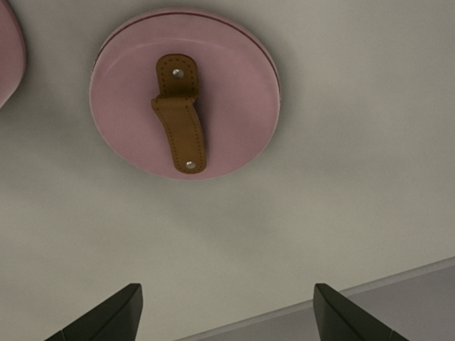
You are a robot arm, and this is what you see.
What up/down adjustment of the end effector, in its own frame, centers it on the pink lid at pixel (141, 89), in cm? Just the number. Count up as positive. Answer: 6
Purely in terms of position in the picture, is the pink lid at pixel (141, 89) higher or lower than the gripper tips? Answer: higher
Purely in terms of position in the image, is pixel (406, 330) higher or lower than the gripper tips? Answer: lower
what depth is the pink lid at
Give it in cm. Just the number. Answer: 19
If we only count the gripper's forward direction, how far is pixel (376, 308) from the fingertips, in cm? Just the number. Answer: 22
